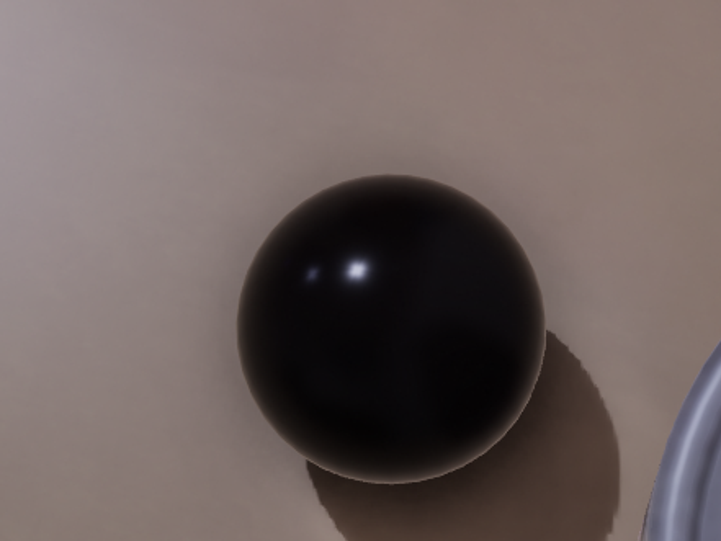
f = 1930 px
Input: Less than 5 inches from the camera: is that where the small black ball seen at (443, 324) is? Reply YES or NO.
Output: NO
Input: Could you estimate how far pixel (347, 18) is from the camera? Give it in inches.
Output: 13.6 inches
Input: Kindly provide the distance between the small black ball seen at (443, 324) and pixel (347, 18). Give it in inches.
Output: 3.4 inches
